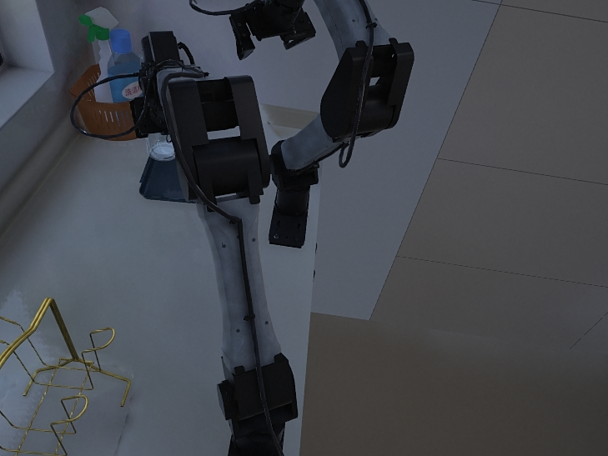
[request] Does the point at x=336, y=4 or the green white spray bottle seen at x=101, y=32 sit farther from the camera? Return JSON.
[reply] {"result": "green white spray bottle seen at x=101, y=32"}
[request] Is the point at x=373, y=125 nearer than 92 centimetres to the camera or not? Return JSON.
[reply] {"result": true}
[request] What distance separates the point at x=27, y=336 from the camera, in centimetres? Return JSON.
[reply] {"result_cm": 50}
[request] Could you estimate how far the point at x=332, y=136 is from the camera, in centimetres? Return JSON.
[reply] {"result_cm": 63}
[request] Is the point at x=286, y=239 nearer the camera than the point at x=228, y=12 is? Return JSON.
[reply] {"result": false}
